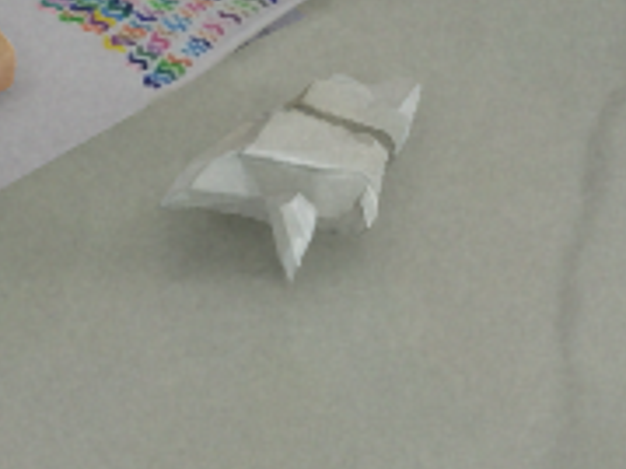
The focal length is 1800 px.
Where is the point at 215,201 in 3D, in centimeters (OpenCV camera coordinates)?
(-4.5, -1.5, 82.1)

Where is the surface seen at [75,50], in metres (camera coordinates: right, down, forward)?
(-0.130, -0.101, 0.979)

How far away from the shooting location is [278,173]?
2.645ft

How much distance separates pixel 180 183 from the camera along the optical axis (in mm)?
816

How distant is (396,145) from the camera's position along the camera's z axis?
2.888 ft

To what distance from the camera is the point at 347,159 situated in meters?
0.815

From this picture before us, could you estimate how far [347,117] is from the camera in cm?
87.3

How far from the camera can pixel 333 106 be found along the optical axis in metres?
0.885

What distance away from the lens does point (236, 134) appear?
2.772 ft

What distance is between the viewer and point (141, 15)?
100.3 centimetres
